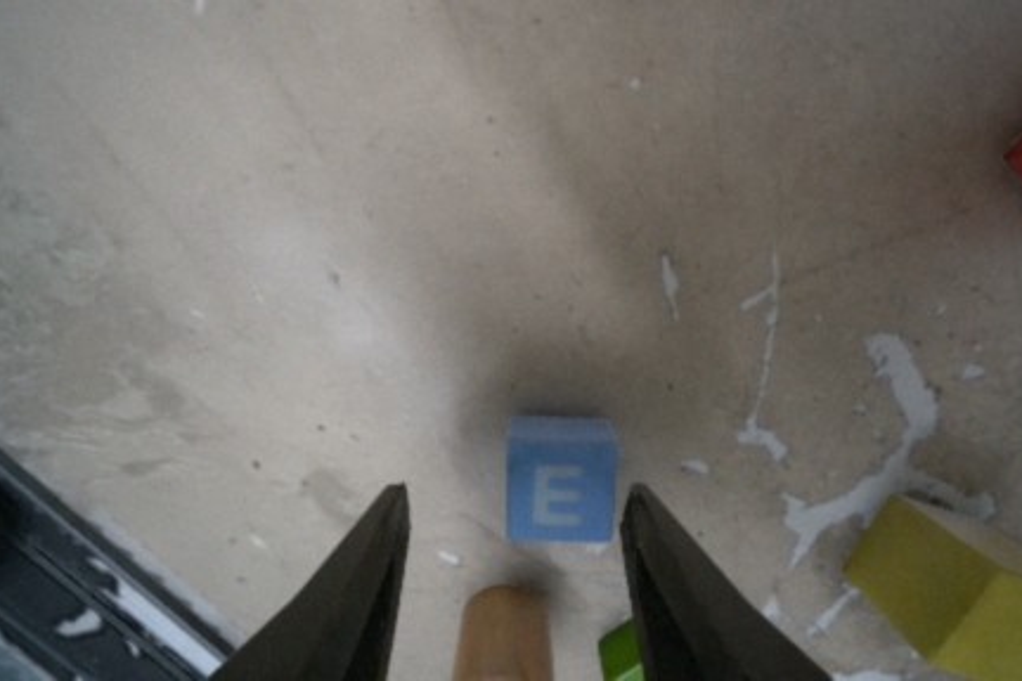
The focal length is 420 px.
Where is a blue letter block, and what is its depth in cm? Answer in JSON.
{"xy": [578, 488], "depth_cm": 10.8}
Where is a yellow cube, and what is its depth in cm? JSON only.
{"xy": [1013, 632], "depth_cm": 9.6}
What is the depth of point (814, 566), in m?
0.129
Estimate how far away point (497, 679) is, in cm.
10.6
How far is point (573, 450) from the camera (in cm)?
10.5
